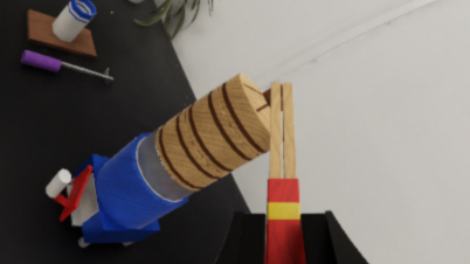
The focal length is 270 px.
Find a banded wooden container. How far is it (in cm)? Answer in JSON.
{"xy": [168, 136], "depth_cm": 21.6}
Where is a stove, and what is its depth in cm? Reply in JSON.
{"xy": [112, 189], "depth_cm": 22.8}
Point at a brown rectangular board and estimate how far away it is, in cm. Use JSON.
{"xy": [84, 37], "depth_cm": 36.9}
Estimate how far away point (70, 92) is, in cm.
31.6
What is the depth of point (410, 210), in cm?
63.1
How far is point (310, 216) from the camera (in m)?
0.107
